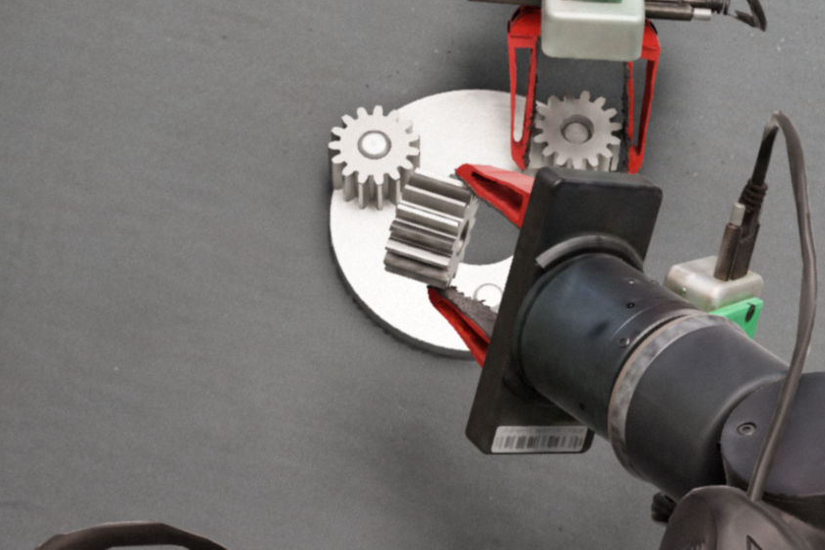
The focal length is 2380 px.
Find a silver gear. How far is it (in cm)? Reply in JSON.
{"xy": [401, 158], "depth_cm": 108.7}
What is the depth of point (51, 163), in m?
1.110
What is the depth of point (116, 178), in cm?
110.9
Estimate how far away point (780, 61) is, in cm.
116.7
